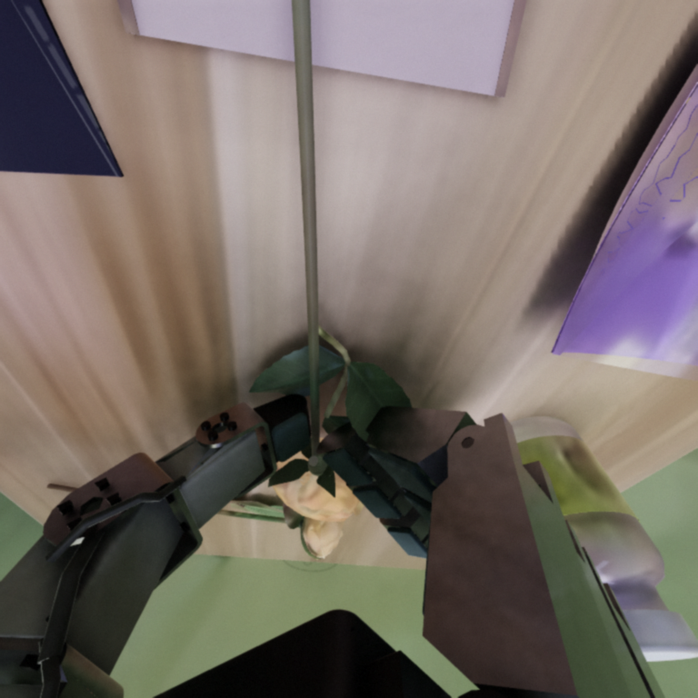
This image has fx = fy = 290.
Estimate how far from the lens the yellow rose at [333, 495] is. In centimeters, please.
16.6
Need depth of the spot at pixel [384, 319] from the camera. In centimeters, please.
15.6
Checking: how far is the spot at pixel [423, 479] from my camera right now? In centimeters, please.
9.4
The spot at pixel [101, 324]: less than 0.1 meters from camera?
No.
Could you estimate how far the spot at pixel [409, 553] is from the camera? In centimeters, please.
16.1
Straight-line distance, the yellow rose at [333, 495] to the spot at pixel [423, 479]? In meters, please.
0.088
